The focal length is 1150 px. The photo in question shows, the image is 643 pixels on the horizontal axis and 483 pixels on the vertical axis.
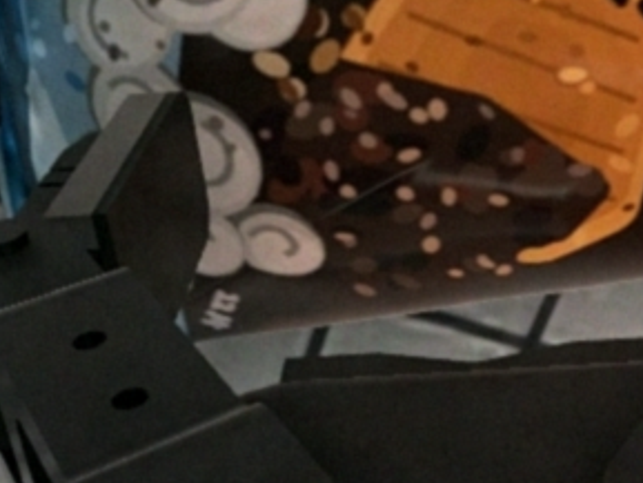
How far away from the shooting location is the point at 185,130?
0.152 metres

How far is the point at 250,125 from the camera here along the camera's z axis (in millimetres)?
162

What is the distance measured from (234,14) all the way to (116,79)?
21mm

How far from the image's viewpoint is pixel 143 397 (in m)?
0.082

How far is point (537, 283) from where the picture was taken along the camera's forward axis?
0.185 meters

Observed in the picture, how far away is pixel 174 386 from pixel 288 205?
0.291 ft

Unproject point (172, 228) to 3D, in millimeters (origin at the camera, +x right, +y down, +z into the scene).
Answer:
(-18, -2, 144)

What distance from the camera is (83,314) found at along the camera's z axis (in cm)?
9.2

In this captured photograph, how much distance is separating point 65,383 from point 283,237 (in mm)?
91

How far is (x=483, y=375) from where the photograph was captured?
0.289 feet

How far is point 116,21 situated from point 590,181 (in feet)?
0.228

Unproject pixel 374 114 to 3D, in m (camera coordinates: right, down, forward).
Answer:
(0.007, -0.017, 0.157)

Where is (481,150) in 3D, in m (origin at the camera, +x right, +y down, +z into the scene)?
(0.022, -0.013, 0.159)

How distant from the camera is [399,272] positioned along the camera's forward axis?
7.14 inches

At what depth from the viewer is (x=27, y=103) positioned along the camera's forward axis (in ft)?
0.596

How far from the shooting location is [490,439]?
0.081m
